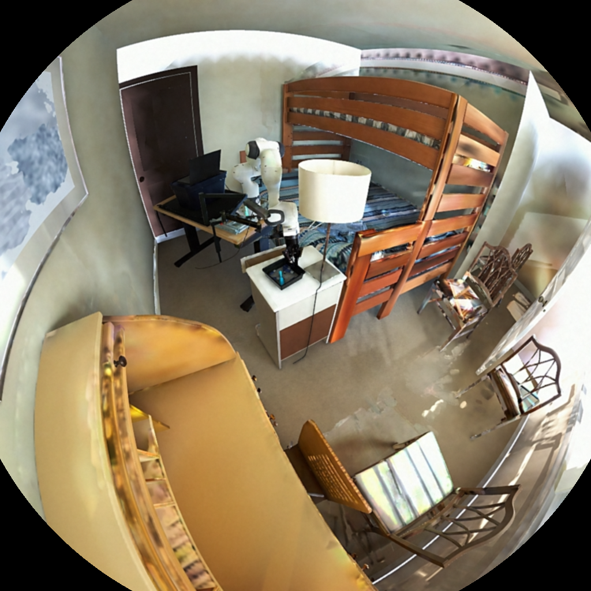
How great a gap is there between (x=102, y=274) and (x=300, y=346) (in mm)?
1302

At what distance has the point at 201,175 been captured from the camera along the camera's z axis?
160.9 cm

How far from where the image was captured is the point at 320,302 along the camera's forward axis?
1.320m

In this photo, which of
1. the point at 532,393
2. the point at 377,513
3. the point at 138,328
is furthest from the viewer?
the point at 532,393

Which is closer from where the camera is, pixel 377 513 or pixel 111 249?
pixel 377 513

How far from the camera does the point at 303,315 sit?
1320 millimetres

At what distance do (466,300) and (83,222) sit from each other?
8.511 feet

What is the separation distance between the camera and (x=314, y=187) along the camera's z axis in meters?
0.831

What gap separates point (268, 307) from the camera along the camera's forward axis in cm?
122.9

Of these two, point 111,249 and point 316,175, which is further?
point 111,249

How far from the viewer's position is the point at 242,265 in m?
1.508

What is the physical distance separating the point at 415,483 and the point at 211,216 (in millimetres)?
2142

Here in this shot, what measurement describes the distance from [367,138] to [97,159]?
187.1cm

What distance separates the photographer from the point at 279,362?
60.80 inches

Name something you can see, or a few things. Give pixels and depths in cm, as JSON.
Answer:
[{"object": "chair", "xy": [400, 476], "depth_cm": 76.4}, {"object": "laptop", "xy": [204, 163], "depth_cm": 153.7}, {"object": "black box", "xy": [269, 268], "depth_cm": 125.8}, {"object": "white table lamp", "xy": [334, 194], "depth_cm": 83.6}]

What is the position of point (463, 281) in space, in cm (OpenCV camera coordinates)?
(151.3, -12.2, 172.1)

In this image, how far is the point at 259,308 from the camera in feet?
4.636

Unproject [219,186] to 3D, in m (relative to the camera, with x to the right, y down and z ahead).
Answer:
(-0.664, -0.949, 1.793)
